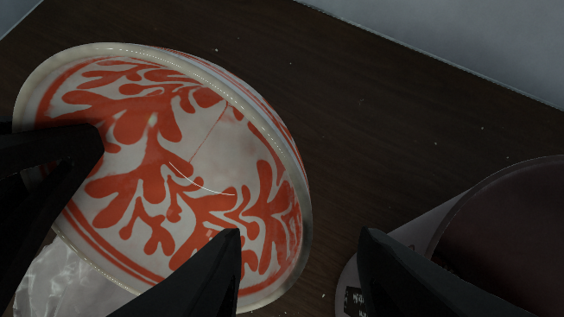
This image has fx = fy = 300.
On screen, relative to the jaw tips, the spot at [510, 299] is lower.
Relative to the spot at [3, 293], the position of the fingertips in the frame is higher.
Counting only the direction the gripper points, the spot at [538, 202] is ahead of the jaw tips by 12.9 centimetres.
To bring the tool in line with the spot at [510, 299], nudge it right.
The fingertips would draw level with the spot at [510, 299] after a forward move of 17.0 centimetres.
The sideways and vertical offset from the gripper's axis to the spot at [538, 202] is 20.2 centimetres right and 6.9 centimetres down.
